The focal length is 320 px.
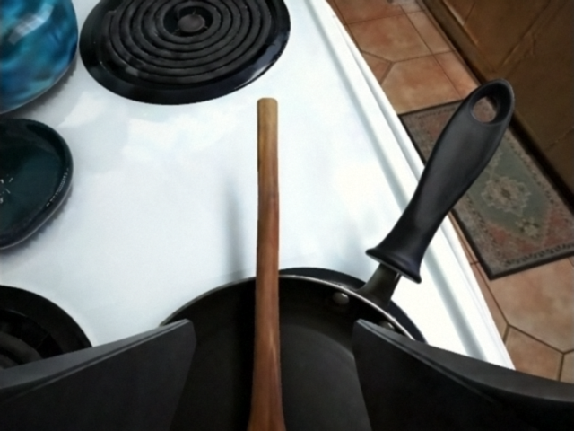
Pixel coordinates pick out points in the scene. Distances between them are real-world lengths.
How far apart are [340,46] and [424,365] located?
0.37 metres

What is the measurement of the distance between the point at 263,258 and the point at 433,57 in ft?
6.02

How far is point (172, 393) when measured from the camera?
89 millimetres

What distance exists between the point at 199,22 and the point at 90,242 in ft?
0.91

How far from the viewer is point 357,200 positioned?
0.28m

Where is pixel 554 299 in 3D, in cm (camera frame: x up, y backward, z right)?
(-29.7, -111.8, 95.0)

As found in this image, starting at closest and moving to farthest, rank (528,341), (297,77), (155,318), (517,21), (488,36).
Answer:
(155,318), (297,77), (528,341), (517,21), (488,36)

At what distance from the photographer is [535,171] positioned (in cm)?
133.5

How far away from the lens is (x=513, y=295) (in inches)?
44.22

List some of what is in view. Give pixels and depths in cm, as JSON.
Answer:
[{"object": "wooden spoon", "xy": [271, 399], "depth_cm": 17.5}]

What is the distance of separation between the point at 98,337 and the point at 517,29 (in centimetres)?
172.5

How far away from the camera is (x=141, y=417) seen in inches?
2.83

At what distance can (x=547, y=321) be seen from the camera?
108.8 centimetres

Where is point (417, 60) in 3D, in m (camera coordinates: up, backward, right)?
(0.796, -1.621, 0.671)

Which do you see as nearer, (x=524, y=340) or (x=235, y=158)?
(x=235, y=158)

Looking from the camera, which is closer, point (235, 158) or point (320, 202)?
point (320, 202)

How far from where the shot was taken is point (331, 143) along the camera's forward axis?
304mm

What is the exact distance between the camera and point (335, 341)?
0.713ft
